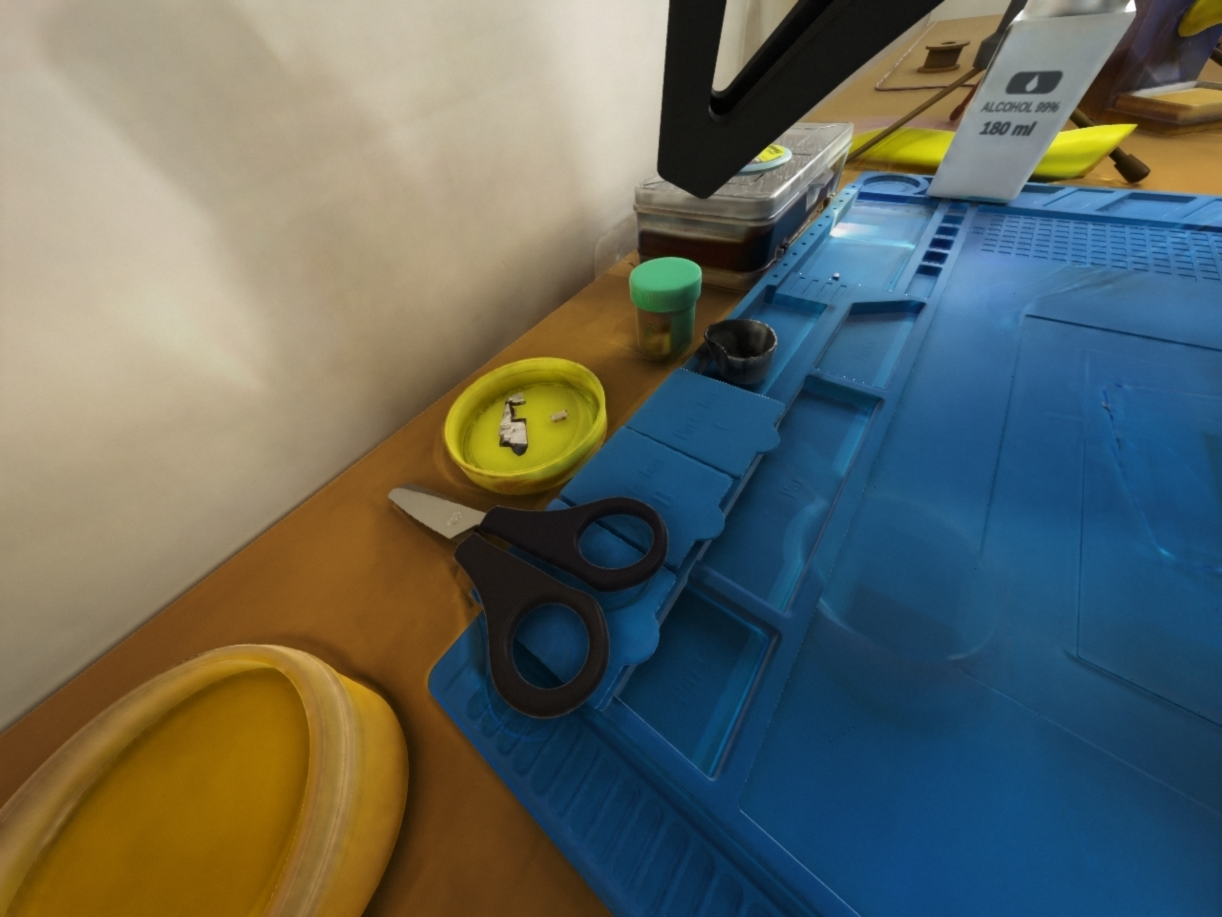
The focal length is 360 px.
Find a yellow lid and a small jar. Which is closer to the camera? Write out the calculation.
Yellow lid: pixel (550, 469), depth ≈ 14.2 cm
Small jar: pixel (663, 336), depth ≈ 18.4 cm
Depths: 14.2 < 18.4
Answer: yellow lid
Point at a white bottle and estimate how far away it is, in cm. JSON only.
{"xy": [996, 159], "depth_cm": 23.1}
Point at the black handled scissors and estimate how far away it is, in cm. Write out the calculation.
Position in the image: (509, 602)
Opposite edges: (516, 709), (529, 510)
Size in the image = √((529 − 516)² + (709 − 510)²) = 199 px
Actual size ≈ 5.5 cm
Depth = focal length × actual size / size in the image = 360 × 5.5 / 199 = 9.9 cm
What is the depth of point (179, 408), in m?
0.128
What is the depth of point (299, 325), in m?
0.146
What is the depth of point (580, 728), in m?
0.098
